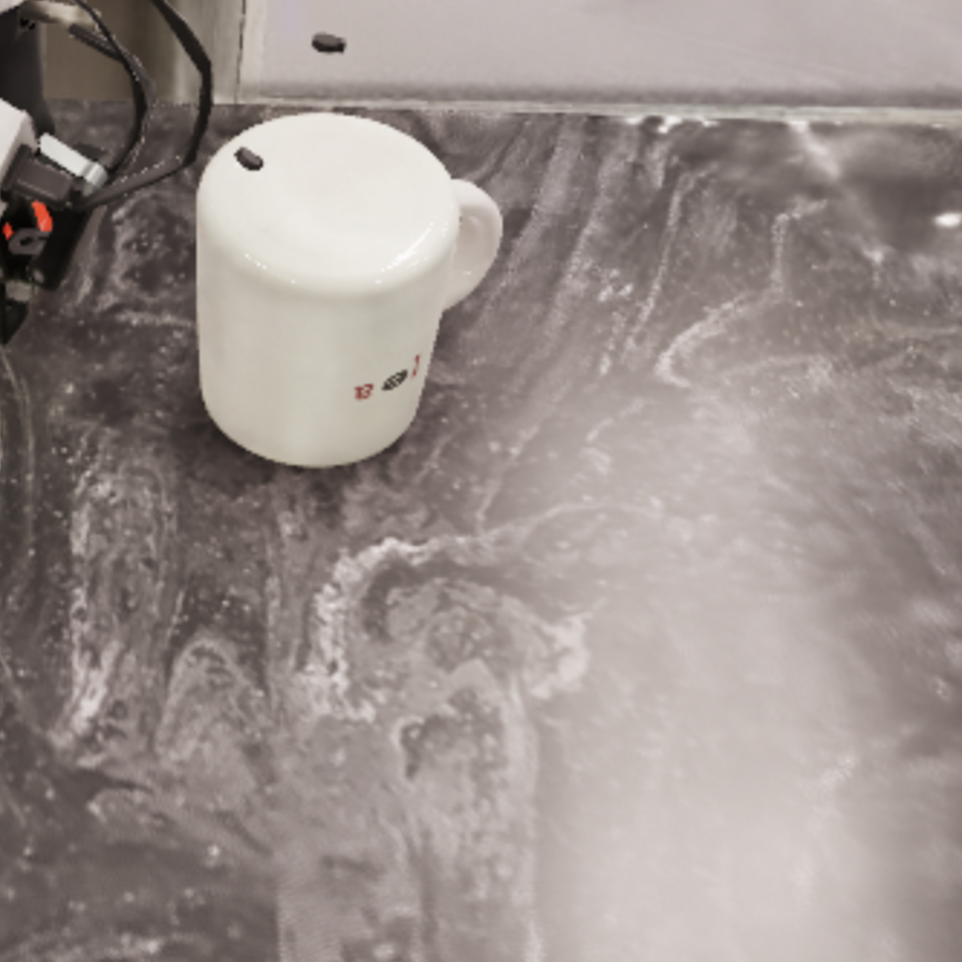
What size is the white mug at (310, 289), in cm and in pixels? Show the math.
Physical size ≈ 13.5 cm
Endpoints: (234, 441), (392, 130)
Size in the image = sqrt((392 - 234)^2 + (441 - 130)^2) = 349 px
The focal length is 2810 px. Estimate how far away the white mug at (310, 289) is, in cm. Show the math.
Distance = focal length * physical size / size in the image = 2810 * 13.5 / 349 = 108.7 cm
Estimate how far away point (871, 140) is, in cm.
125.1
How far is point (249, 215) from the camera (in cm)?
105.1
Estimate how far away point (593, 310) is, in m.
1.178
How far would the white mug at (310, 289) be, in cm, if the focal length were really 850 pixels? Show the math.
Distance = focal length * physical size / size in the image = 850 * 13.5 / 349 = 32.9 cm
